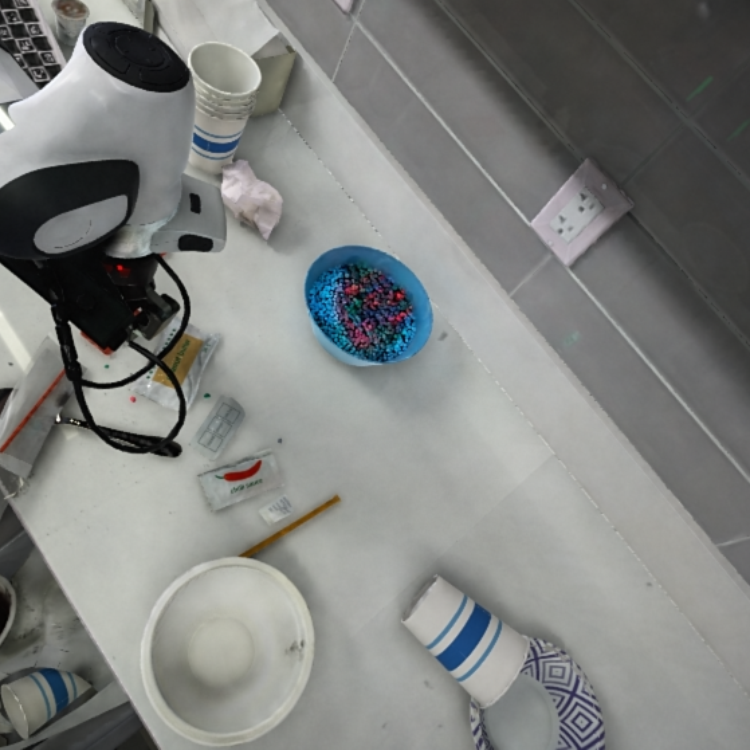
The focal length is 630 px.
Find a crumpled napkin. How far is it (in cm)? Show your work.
Location: (246, 195)
Opposite edges: (221, 170), (276, 225)
Size in the image = sqrt((276 - 221)**2 + (225 - 170)**2) = 78 px
True size ~ 11.0 cm
Distance = focal length * true size / size in the image = 630 * 11.0 / 78 = 88.8 cm
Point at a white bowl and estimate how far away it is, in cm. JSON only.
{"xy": [254, 664], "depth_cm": 62.3}
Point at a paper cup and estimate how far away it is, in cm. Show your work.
Location: (47, 699)
Opposite edges: (8, 717), (65, 671)
Size in the image = sqrt((65 - 8)**2 + (717 - 671)**2) = 73 px
True size ~ 10.9 cm
Distance = focal length * true size / size in the image = 630 * 10.9 / 73 = 94.1 cm
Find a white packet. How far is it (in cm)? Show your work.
Location: (250, 478)
Opposite edges: (205, 492), (277, 466)
Size in the image = sqrt((277 - 205)**2 + (492 - 466)**2) = 77 px
True size ~ 8.7 cm
Distance = focal length * true size / size in the image = 630 * 8.7 / 77 = 71.2 cm
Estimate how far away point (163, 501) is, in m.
0.67
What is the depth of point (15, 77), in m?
0.41
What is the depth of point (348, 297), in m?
0.82
